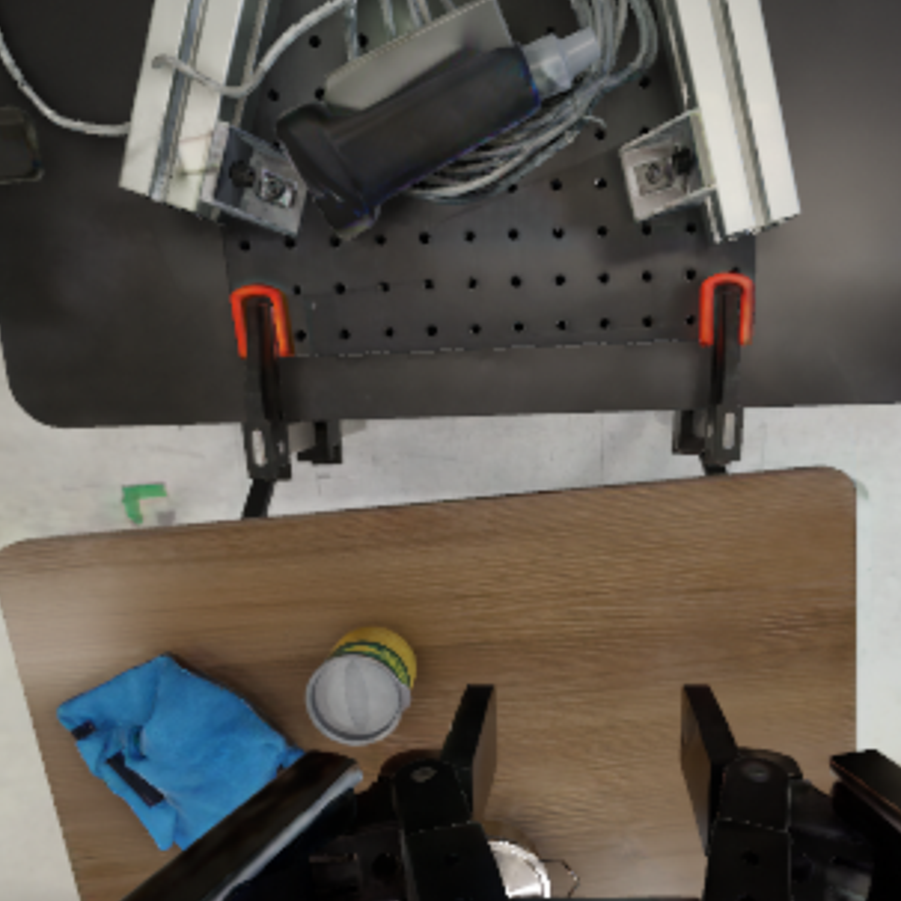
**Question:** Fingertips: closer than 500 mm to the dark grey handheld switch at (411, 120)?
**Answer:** Yes

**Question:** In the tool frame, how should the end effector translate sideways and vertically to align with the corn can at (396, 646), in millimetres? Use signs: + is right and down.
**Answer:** -126, 118

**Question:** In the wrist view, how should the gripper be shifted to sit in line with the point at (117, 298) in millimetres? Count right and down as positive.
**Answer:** -265, -118

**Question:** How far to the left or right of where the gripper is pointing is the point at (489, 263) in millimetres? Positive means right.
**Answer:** -48

